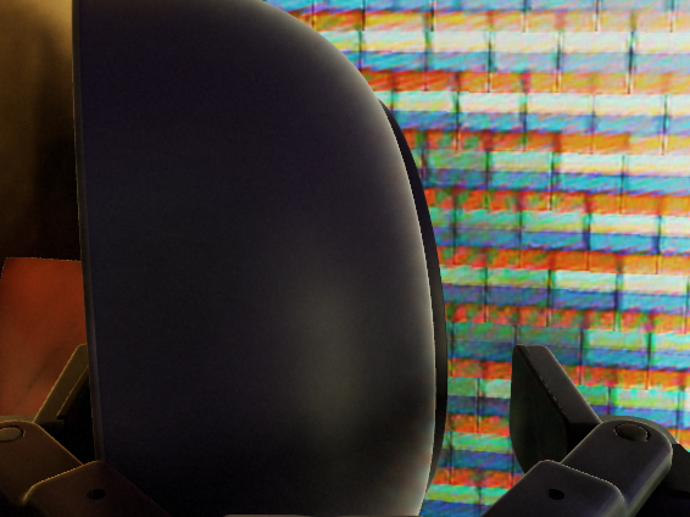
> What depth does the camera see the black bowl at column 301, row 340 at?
It's about 0.138 m away.
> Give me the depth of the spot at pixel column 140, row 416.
It's roughly 0.126 m from the lens.
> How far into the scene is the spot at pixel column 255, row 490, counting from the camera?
I'd say 0.137 m.
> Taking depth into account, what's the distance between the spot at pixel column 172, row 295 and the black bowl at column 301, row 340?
Around 0.023 m.
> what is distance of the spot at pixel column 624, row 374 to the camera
Somewhere near 0.603 m.
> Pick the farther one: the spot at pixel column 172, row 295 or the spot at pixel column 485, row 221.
The spot at pixel column 485, row 221 is further away.
